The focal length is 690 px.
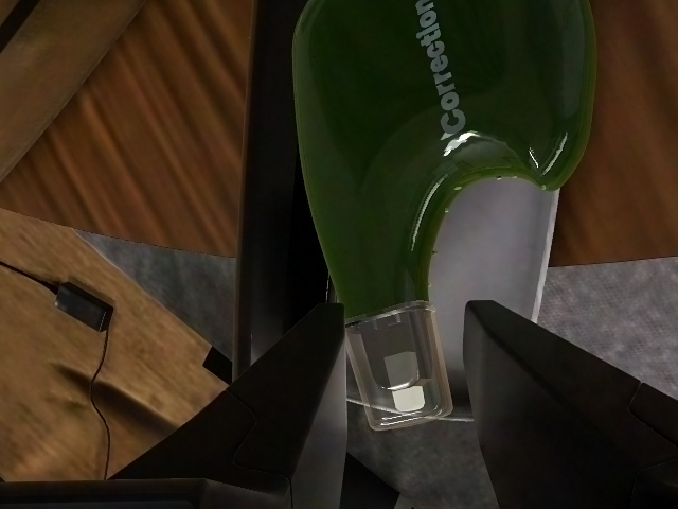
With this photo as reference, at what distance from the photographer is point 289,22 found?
0.14 m

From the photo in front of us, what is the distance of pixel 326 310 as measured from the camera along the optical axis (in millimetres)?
101

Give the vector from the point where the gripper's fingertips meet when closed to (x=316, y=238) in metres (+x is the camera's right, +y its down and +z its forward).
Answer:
(-0.015, -0.017, 0.096)

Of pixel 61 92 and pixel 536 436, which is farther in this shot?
pixel 61 92

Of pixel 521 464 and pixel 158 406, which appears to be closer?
pixel 521 464

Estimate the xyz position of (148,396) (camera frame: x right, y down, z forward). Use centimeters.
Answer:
(-37.4, 27.8, 135.9)

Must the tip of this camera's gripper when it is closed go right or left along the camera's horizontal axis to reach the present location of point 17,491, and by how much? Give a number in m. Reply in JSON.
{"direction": "left", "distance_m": 0.024}

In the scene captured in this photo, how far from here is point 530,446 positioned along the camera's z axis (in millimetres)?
79

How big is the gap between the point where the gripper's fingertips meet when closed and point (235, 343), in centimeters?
5.6

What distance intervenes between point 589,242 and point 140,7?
0.516ft

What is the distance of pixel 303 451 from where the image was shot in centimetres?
6.2

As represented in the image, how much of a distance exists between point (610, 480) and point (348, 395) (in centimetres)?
15.3

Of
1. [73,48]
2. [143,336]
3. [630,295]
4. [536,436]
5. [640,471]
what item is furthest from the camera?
[143,336]

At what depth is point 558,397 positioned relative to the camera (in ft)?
0.23

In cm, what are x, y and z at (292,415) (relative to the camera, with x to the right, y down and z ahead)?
(-0.4, 1.6, 6.8)

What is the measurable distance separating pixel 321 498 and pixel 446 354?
13.8 cm

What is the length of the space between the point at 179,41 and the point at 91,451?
4.499 ft

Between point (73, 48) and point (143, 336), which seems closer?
point (73, 48)

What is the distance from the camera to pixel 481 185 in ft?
0.65

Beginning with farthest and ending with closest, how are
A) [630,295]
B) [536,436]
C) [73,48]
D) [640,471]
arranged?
[630,295] → [73,48] → [536,436] → [640,471]

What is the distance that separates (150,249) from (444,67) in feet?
2.42

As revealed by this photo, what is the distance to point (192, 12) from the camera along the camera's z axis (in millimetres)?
219

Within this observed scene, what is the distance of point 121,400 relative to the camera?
138.1 cm

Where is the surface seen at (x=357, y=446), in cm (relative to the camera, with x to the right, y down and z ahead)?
(2.1, 22.0, 79.1)

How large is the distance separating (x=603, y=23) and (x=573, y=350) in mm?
135

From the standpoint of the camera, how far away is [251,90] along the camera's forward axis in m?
0.14

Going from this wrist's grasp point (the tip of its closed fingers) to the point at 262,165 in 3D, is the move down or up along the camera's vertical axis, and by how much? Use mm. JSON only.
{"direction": "up", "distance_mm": 31}
